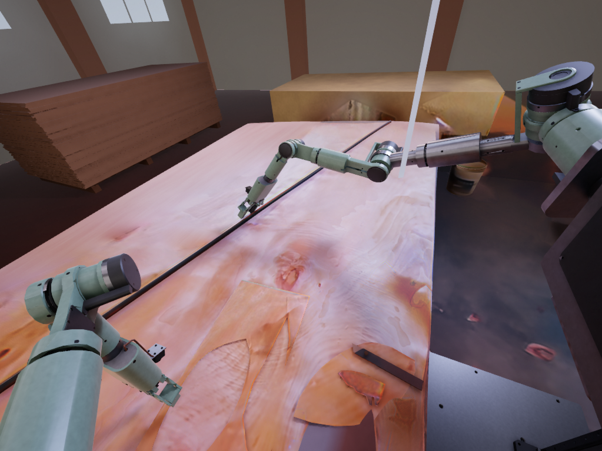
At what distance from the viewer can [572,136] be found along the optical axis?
1.365ft

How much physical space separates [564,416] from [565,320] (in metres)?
0.782

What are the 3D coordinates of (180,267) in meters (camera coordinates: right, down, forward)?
(-0.415, 0.145, 0.842)

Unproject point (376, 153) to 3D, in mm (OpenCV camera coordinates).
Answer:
(238, -226, 768)

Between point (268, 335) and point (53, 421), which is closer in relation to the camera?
point (53, 421)

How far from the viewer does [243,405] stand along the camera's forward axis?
0.520m

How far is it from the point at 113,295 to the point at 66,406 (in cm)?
12.8

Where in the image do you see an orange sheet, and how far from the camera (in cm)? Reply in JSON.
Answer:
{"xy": [256, 306], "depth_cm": 69.4}

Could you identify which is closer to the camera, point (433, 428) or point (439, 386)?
point (433, 428)

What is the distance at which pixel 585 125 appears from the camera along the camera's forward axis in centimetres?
40.8

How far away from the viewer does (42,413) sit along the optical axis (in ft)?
0.634

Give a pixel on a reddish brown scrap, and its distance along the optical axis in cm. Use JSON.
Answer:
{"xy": [366, 389], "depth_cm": 53.8}

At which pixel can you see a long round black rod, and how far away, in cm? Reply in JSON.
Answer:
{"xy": [110, 314], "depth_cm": 71.7}

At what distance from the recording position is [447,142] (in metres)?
0.643

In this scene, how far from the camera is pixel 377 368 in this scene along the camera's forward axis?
0.573 m

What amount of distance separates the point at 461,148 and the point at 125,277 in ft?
2.453

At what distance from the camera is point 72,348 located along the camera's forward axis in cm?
26.2

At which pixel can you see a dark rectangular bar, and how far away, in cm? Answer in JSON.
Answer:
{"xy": [419, 383], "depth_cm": 54.9}

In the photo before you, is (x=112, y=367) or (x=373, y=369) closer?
(x=112, y=367)

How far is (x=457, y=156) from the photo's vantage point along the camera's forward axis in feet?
2.067

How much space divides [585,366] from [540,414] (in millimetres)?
771
